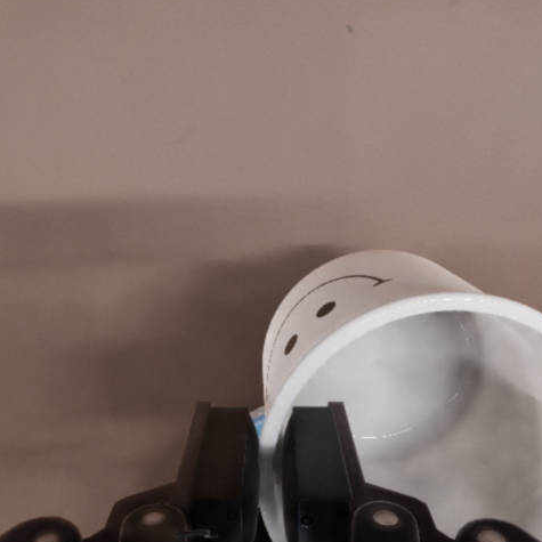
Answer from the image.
**how far between point (307, 34) and point (120, 86)
Measure in m. Round it. Tell me briefly.**
Somewhere around 0.08 m.

**When you look at this photo, can you tell me which of the two, point (328, 269) or point (307, 34), is positioned farther away from the camera that took it? Answer in a sentence.**
Point (307, 34) is the farther one.

**I'd like the distance from the camera to point (120, 86). Measure in m. Round it. Tell me briefly.**
Maybe 0.26 m.

**how far away is point (62, 293) from the camera in this shot
Measure in m. Round it. Answer in a sentence.**
I'd say 0.28 m.

**Estimate depth: point (268, 205). Measure in m. Round it. Tell me briefly.**
About 0.27 m from the camera.

**Compute the depth of point (366, 162) in camera coordinates. Measure in m. Round it. Tell me briefly.**
Looks like 0.27 m.

